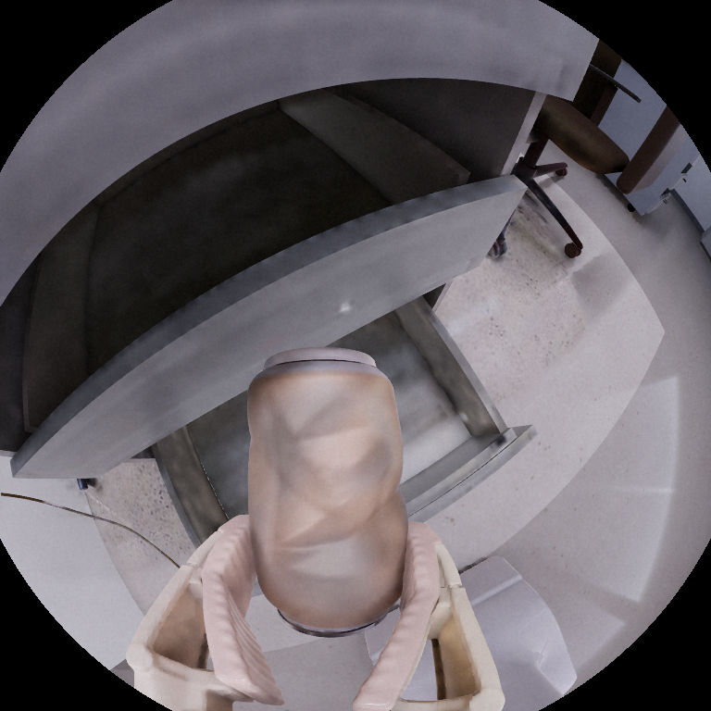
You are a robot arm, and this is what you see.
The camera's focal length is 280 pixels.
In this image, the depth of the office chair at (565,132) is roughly 34.7 centimetres.
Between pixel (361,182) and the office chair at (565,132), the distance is 54.0 centimetres.
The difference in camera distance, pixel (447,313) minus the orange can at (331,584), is 65.0 centimetres.
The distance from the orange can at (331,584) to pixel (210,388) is 19.8 centimetres.
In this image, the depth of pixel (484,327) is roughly 71.0 centimetres.
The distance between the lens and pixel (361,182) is 33.5 centimetres.
